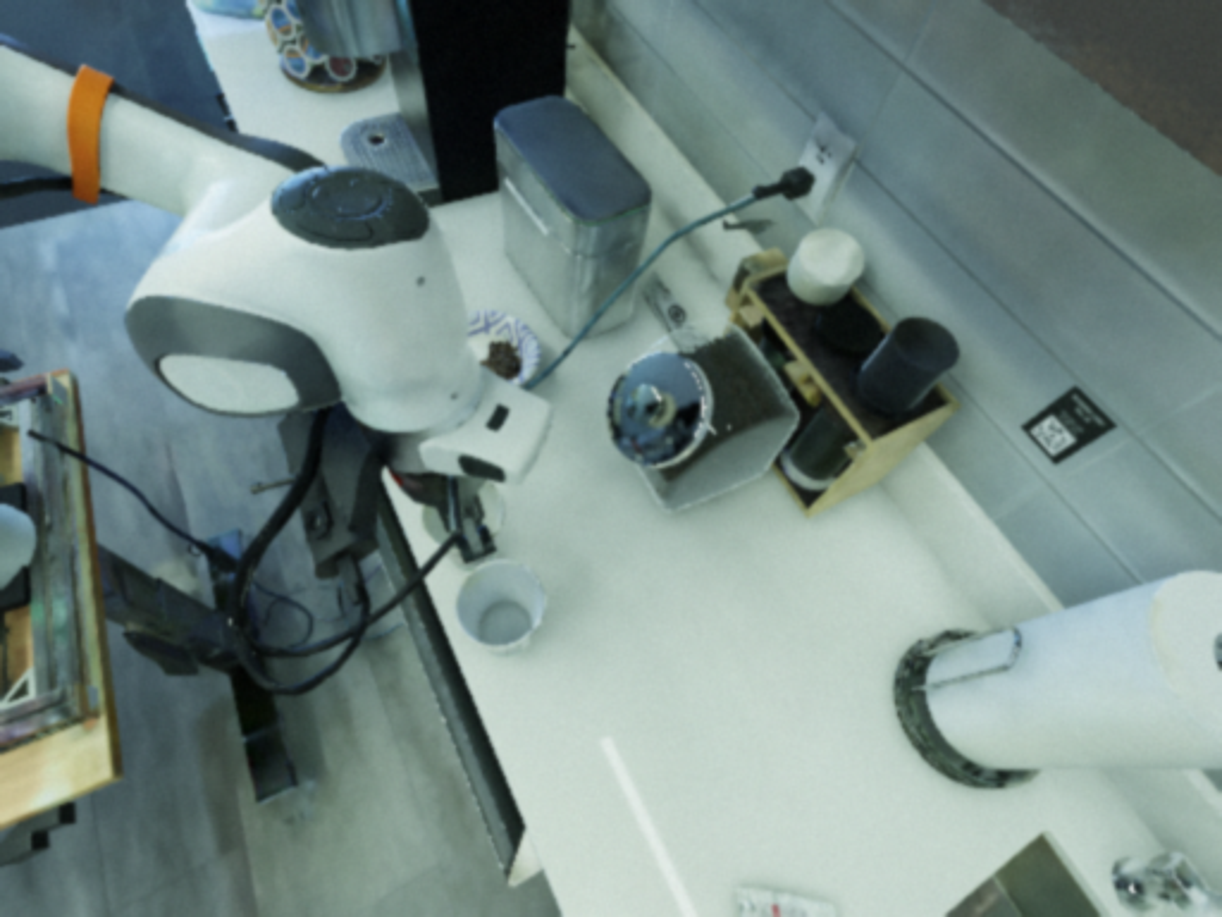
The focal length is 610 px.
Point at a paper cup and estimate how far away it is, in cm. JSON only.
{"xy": [500, 622], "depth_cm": 69.3}
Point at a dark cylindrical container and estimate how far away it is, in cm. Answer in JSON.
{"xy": [900, 390], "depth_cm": 62.9}
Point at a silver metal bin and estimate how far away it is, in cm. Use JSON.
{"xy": [566, 194], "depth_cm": 74.0}
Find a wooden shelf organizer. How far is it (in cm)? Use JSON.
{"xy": [764, 275], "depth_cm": 73.7}
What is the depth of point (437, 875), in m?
1.298
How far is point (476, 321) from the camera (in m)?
0.877
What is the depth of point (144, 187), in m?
0.370
